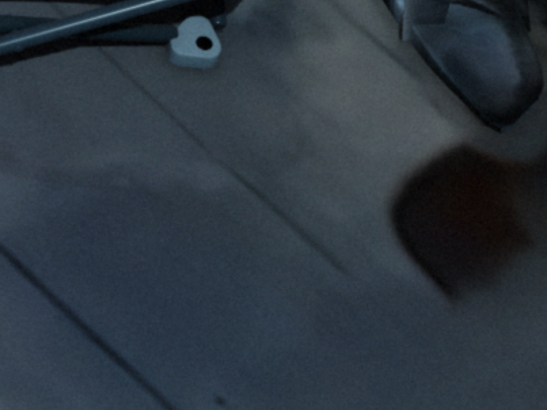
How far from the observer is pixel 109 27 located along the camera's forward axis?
1667 millimetres

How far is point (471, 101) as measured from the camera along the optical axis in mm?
1753

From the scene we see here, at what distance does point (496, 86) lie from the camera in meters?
1.767

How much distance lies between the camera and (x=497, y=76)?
1.773m

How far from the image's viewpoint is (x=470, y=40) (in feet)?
5.862

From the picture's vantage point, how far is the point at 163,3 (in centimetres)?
161.2

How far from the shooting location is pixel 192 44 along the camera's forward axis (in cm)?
171.1

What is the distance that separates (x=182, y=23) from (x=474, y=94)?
259mm

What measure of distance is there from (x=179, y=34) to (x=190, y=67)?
0.095ft

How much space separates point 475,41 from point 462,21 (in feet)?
0.076

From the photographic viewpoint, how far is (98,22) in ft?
5.277

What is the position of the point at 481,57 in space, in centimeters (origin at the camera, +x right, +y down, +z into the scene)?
(18.1, -12.9, 177.9)

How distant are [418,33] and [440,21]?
0.025m

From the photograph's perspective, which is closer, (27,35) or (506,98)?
(27,35)

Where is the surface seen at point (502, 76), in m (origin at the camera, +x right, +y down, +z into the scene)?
(0.200, -0.112, 1.774)

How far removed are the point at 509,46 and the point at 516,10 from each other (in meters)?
0.043

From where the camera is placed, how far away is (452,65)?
5.796ft

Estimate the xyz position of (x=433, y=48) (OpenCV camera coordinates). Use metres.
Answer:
(0.139, -0.136, 1.772)

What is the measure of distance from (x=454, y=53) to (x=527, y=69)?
0.068 m
